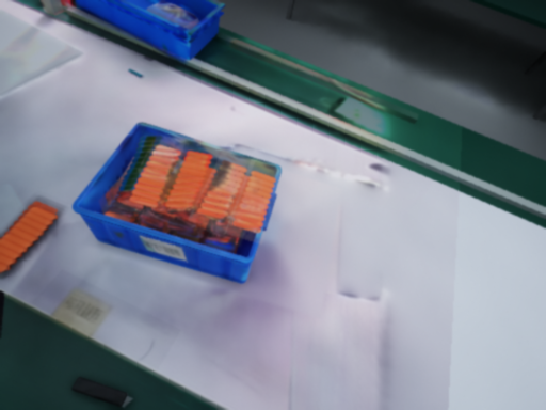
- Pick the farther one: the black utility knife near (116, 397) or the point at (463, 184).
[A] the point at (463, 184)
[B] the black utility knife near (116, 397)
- [A] the point at (463, 184)
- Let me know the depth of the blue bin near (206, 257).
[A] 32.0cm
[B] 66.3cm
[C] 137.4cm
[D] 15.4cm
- [B] 66.3cm
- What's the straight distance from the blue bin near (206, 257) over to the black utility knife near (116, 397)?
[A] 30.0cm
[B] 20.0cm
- [A] 30.0cm
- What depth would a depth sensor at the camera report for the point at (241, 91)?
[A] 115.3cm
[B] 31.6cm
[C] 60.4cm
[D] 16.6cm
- [A] 115.3cm
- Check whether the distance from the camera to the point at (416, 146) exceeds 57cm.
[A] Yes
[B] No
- [A] Yes
